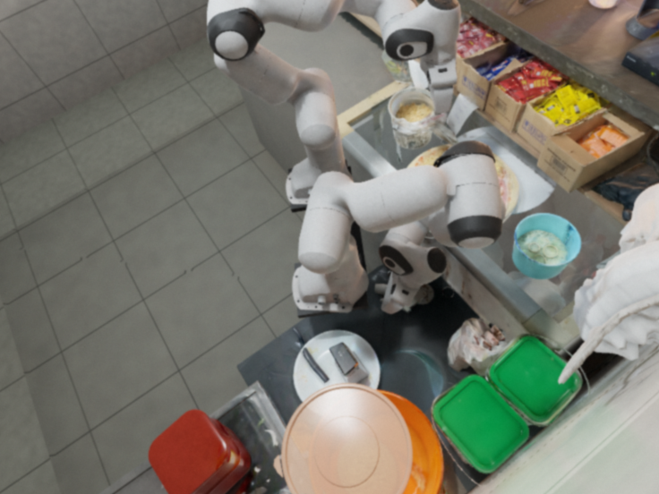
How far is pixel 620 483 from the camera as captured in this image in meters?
0.275

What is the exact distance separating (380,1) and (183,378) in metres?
1.844

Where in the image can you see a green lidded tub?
(525, 419)

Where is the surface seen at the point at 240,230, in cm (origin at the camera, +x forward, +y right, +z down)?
(260.4, -49.9, -9.4)

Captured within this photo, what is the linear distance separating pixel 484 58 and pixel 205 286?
172.3cm

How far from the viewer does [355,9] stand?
3.598 ft

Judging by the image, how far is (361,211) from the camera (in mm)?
943

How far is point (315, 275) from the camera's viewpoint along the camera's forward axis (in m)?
1.268

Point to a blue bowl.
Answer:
[565, 231]

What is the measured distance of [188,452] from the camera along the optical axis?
40.57 inches

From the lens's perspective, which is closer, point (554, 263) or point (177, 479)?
point (177, 479)

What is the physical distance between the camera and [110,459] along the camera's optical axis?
2.083m

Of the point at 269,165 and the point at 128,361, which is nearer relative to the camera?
the point at 128,361

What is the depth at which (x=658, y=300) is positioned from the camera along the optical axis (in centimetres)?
61.0

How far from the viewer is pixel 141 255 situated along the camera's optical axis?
2612mm

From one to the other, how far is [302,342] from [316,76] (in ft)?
2.582

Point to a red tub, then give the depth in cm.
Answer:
(204, 447), 103.0 cm

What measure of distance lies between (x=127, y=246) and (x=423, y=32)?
216.7 cm

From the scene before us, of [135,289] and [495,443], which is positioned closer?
[495,443]

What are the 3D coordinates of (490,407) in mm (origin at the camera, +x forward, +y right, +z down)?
(1144, 396, 396)
